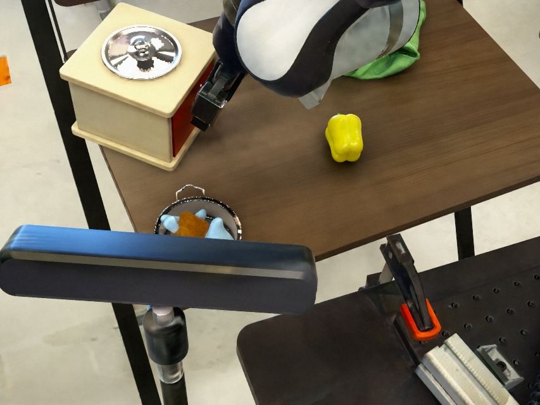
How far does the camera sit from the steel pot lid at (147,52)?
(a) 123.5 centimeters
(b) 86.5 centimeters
(b) 86.5 centimeters
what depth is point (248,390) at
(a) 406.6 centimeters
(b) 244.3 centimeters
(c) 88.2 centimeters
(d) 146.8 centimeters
(d) 146.8 centimeters
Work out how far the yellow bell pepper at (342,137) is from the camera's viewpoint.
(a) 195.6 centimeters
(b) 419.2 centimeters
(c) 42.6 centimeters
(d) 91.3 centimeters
(d) 91.3 centimeters
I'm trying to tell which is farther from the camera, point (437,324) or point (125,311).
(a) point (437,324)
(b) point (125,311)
(b) point (125,311)
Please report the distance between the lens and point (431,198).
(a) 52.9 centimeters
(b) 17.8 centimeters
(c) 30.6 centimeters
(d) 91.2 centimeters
(d) 91.2 centimeters
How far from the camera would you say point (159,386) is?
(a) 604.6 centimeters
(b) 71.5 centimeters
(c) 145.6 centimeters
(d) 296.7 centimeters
(c) 145.6 centimeters
